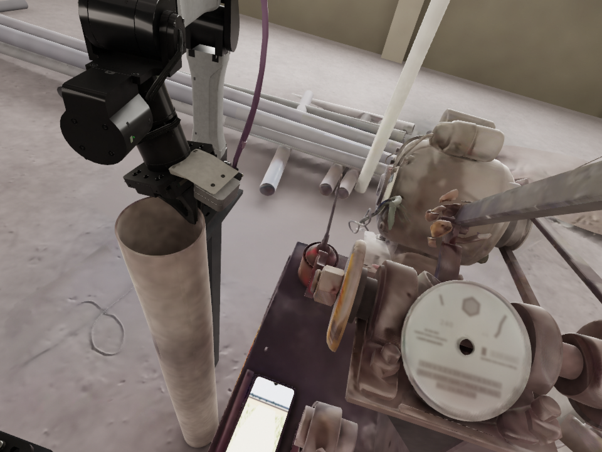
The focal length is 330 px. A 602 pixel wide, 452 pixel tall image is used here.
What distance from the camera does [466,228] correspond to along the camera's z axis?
0.39m

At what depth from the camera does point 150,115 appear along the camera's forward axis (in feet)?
1.13

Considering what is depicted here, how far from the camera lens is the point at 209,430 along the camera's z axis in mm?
1088

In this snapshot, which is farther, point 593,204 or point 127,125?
point 127,125

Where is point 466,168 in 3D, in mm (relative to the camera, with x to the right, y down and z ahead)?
(254, -88, 501)

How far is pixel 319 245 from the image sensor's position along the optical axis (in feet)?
2.16

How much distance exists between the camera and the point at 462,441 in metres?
0.29

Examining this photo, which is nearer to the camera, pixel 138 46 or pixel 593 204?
pixel 593 204

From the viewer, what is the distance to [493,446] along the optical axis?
0.882 feet

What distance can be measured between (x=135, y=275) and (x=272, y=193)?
193.0 centimetres

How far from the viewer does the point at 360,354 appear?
31.8 centimetres

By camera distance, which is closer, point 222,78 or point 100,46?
point 100,46

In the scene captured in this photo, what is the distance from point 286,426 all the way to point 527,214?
0.47m

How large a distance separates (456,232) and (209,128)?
0.47 metres

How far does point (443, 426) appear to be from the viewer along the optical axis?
27.4cm

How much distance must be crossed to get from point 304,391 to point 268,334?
12.0 cm

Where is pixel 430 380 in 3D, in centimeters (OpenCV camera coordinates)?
(11.2, 13.3, 28.2)
